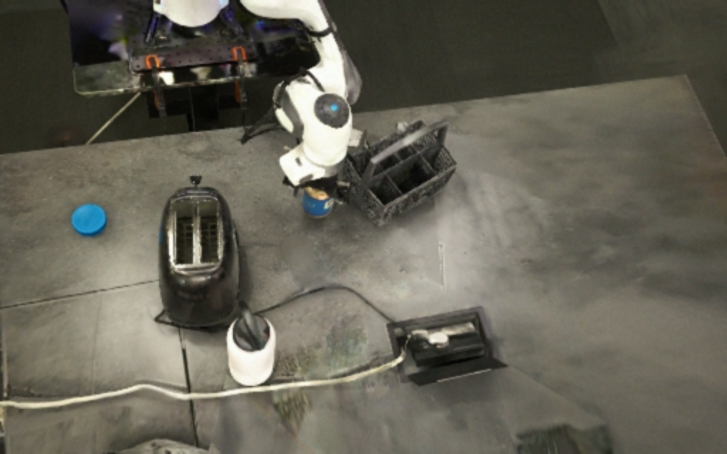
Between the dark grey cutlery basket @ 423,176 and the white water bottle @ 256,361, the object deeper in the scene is the dark grey cutlery basket.
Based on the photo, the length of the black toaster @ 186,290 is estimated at 0.3 m.
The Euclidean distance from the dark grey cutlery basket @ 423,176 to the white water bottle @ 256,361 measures 0.6 m.
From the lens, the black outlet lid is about 1.6 m away.
